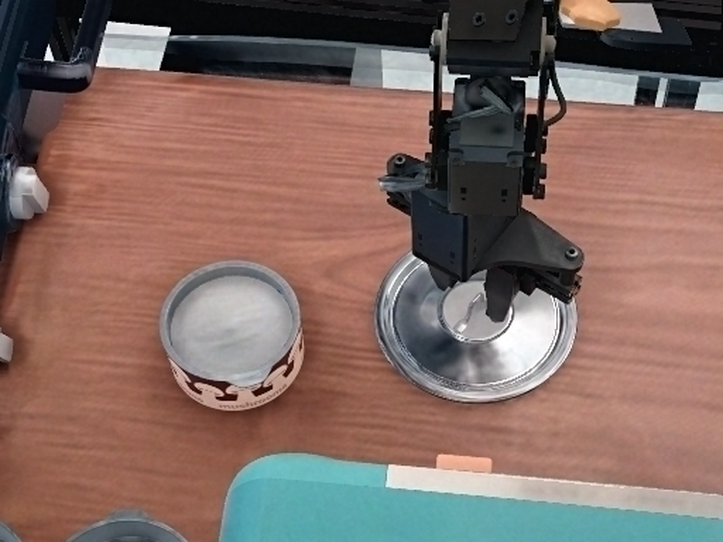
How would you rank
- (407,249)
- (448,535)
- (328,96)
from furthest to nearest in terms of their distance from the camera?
1. (328,96)
2. (407,249)
3. (448,535)

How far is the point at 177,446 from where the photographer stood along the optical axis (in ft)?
2.116

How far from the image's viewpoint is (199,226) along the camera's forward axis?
28.22 inches

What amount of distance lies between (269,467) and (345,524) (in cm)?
3.4

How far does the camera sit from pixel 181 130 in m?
0.754

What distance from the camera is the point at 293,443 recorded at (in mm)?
643

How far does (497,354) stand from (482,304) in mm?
29

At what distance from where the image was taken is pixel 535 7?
49.5 cm

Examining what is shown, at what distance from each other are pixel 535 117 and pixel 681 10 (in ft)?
1.087

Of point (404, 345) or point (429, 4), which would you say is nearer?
point (404, 345)

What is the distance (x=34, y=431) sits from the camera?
25.71 inches

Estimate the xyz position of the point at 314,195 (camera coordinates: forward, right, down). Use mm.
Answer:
(725, -25, -40)

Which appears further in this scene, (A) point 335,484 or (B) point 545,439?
(B) point 545,439

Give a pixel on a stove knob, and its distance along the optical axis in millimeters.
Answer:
(34,196), 702 millimeters

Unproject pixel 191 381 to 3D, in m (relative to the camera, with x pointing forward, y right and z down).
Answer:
(0.641, -0.080, 0.052)

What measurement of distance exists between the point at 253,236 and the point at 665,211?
21.5 centimetres

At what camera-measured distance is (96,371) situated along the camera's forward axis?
0.670 metres

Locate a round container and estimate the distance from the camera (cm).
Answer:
[211,339], 64.9 cm

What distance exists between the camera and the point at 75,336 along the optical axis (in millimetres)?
682
